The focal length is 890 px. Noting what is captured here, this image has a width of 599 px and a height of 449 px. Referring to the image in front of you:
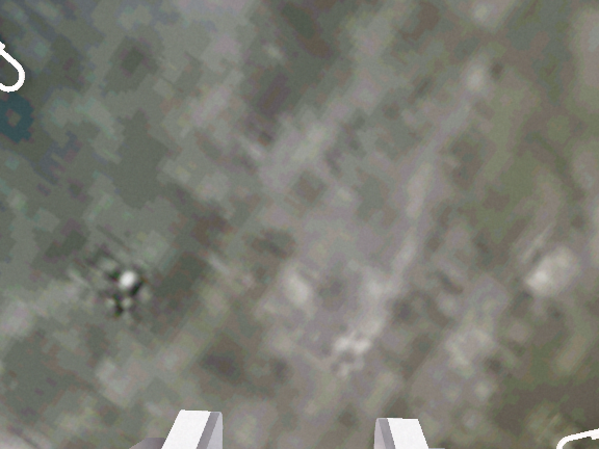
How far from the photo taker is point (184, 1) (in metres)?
0.19

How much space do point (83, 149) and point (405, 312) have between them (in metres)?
0.08

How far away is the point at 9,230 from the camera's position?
195mm

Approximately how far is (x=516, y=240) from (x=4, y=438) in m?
0.12

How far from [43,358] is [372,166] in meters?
0.08

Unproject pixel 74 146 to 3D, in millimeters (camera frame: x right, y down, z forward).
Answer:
(-48, -17, 192)

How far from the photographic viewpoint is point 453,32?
0.19 metres

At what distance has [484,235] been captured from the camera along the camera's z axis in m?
0.19

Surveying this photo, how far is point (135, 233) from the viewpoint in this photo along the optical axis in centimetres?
19.5

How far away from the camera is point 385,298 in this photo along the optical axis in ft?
0.64

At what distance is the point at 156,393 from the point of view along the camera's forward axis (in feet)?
0.65

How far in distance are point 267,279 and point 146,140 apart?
4.0 centimetres

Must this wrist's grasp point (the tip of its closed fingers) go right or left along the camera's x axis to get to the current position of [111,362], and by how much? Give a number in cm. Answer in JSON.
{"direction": "left", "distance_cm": 4.1}

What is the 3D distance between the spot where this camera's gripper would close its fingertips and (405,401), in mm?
57

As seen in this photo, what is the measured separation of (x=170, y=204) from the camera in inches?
7.63

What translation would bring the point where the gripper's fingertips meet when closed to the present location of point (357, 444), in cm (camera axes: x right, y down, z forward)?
(1.3, 0.6, 5.3)

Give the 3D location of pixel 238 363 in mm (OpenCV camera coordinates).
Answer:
(-13, 31, 198)

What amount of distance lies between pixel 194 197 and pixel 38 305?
0.04 meters

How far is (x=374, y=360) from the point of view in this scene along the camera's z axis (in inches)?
7.78

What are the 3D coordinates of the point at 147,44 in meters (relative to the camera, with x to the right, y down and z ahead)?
(-0.032, -0.038, 0.189)

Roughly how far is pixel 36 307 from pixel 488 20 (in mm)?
115
